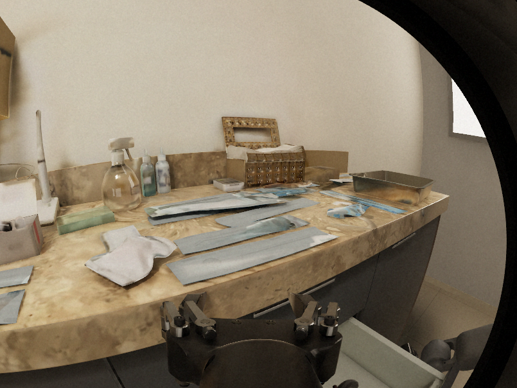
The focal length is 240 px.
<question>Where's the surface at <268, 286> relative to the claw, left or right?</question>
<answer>Right.</answer>
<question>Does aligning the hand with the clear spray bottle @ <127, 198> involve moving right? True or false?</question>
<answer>False.</answer>
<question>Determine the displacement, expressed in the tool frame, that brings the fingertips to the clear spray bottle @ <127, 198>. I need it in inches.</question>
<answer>Left 9.4 in / up 4.7 in / forward 9.4 in.</answer>
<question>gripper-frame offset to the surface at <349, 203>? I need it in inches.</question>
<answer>Right 9.5 in / up 4.3 in / forward 11.2 in.</answer>
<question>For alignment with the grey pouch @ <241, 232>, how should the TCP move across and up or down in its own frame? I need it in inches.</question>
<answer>Left 0.2 in / up 2.1 in.</answer>
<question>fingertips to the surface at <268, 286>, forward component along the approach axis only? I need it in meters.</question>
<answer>0.038 m.</answer>
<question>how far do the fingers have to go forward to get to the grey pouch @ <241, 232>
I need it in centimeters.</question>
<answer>11.8 cm.</answer>
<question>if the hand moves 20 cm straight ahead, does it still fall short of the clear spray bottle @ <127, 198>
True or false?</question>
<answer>True.</answer>
